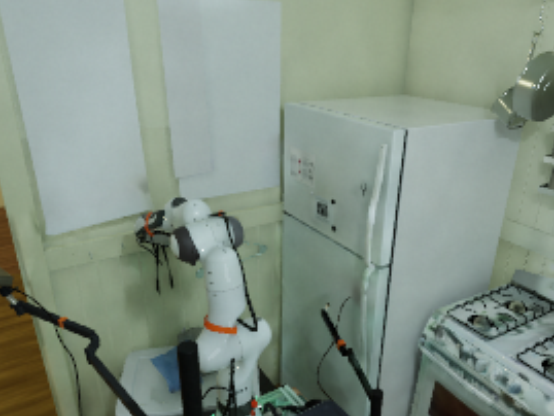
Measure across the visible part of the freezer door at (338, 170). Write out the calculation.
Physical size ≈ 52.8 cm
Opposite edges: (330, 238), (345, 115)
Size in the image = √((345 - 330)² + (238 - 115)²) = 124 px
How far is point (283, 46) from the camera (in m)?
2.03
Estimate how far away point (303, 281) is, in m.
2.24
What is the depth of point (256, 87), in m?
2.02
